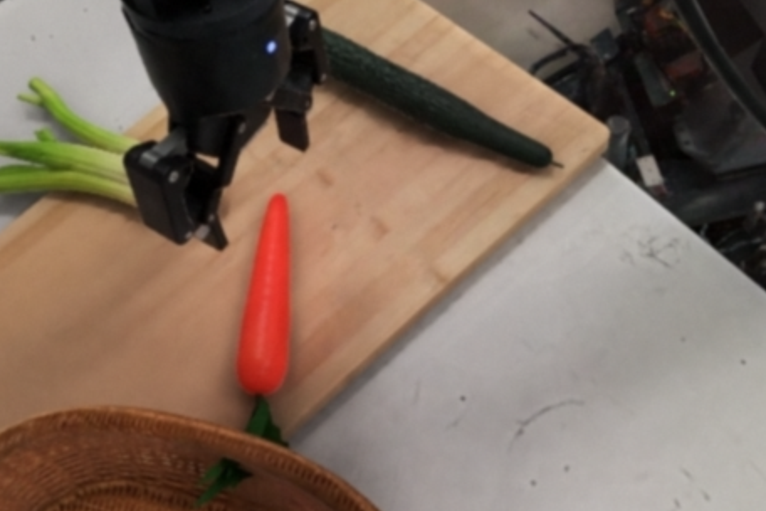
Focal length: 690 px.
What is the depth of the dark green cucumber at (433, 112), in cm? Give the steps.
Physical size ≈ 3.6 cm
Edge pixels: (426, 127), (446, 89)
Size in pixels = √((446 - 426)² + (127 - 89)²) = 43 px
Depth = focal length × physical size / size in pixels = 690 × 3.6 / 43 = 57.8 cm
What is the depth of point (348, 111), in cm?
64.4
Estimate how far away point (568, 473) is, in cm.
49.0
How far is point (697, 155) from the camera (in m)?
0.894
